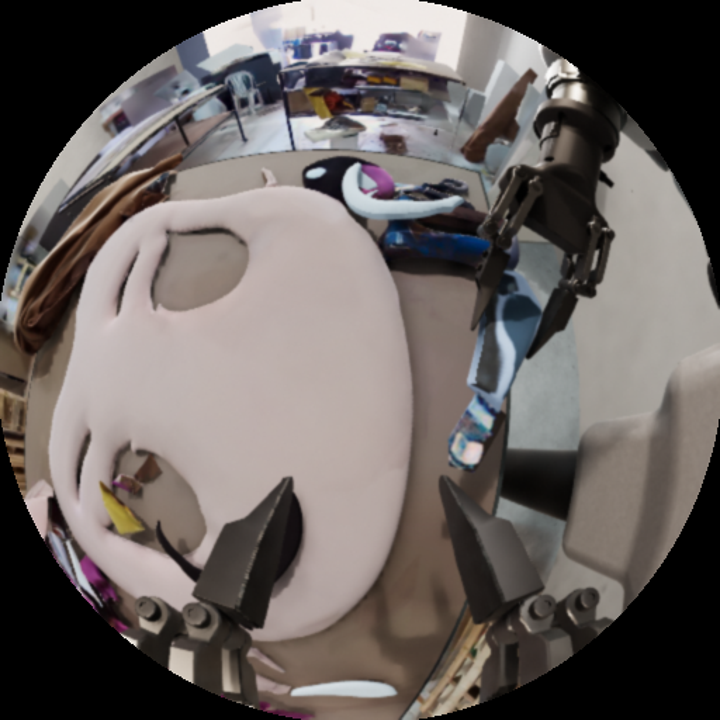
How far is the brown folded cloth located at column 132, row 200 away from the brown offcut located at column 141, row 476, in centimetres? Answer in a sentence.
It's about 63.5 centimeters.
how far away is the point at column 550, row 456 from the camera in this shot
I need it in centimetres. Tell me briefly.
Depth: 33.9 centimeters.
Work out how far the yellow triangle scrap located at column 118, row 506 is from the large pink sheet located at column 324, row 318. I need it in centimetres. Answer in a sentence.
My estimate is 42.3 centimeters.
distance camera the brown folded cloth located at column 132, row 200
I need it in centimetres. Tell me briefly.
Roughly 35.2 centimeters.
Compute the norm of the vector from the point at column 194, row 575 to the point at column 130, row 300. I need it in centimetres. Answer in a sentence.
My estimate is 44.1 centimeters.
